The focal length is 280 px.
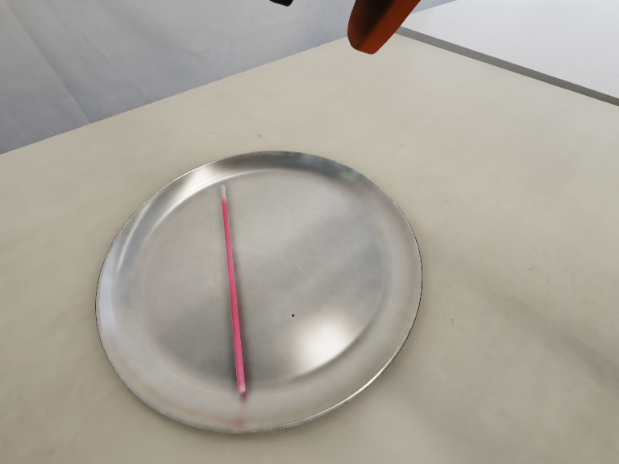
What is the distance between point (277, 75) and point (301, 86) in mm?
59

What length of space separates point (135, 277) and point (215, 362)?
103mm

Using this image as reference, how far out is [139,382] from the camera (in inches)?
6.86

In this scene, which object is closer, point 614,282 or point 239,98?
point 614,282

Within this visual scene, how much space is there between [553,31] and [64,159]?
92.9cm

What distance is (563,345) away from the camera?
0.202m

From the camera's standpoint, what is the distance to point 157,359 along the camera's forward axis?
19.2 centimetres

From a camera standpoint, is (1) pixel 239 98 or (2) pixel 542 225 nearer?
(2) pixel 542 225

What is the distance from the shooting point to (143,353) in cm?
19.3

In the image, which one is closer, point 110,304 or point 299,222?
point 110,304

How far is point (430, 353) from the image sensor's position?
19.9 cm

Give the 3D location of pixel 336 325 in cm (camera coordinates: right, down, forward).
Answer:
(2.0, 7.0, 20.9)

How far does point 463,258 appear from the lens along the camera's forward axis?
0.815 feet

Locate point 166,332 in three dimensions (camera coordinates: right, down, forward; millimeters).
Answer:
(-106, 74, 205)

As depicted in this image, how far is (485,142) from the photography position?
1.173 ft

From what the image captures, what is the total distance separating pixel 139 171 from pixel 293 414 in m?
0.301

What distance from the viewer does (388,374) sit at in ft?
0.624
